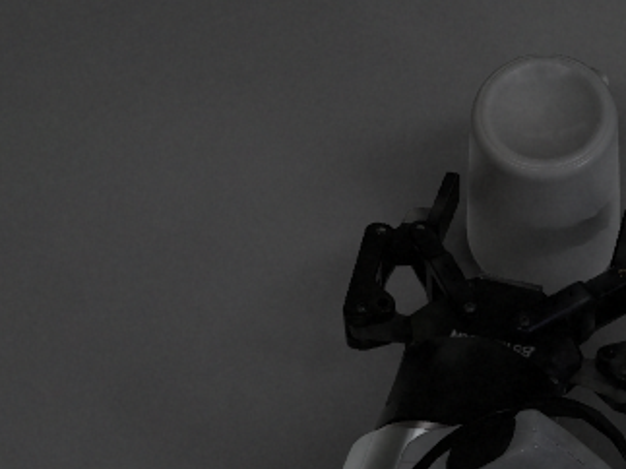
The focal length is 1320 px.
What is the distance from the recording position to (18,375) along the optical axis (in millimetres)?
738

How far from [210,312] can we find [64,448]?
10.5 centimetres

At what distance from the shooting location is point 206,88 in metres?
0.801

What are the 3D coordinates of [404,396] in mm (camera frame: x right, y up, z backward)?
(39, -69, -558)

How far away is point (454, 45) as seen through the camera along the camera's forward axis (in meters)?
0.788

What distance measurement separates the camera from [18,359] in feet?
2.434

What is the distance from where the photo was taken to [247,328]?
72.9 centimetres

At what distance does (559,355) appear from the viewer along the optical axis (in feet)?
1.922

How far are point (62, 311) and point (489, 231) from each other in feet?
0.810

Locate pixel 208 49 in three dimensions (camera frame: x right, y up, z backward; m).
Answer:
(-0.064, 0.113, -0.813)

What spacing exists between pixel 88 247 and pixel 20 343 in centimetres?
6.6

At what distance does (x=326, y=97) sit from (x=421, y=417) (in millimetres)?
290

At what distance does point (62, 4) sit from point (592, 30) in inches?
13.04

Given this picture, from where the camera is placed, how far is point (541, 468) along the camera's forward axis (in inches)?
18.92

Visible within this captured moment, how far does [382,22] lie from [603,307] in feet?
0.857

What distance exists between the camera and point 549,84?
621 mm

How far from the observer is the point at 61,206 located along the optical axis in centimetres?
78.0

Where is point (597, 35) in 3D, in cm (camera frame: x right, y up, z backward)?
(17.0, 11.9, -77.6)
